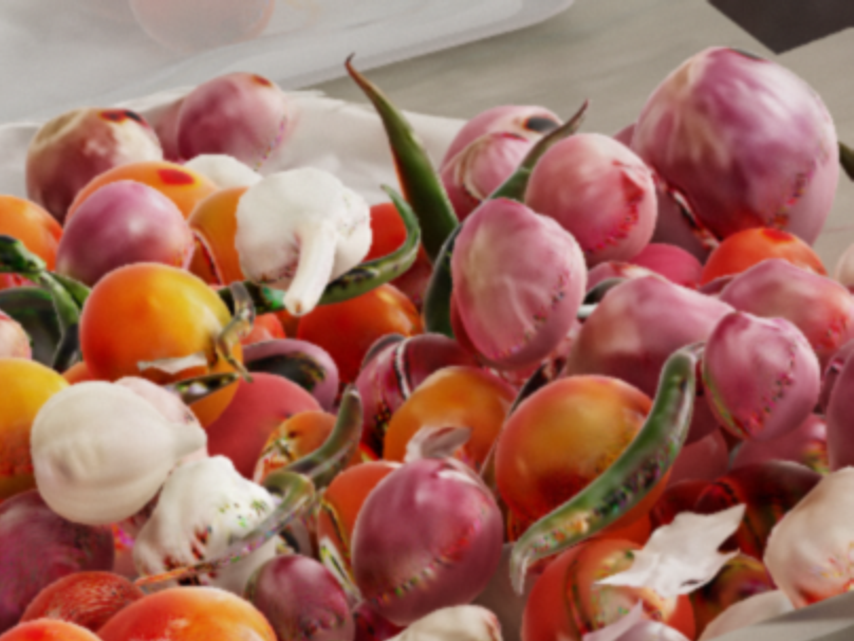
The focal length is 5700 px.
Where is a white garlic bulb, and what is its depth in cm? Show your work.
Pixel: (301, 214)
Edge pixels: (257, 285), (340, 179)
Span in pixels = √((340 - 257)² + (285 - 179)²) = 135 px
Actual span ≈ 3.7 cm
Distance = focal length × actual span / span in pixels = 5700 × 3.7 / 135 = 156.2 cm
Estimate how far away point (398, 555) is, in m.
1.439
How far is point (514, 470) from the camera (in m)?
1.452
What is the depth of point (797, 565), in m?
1.381
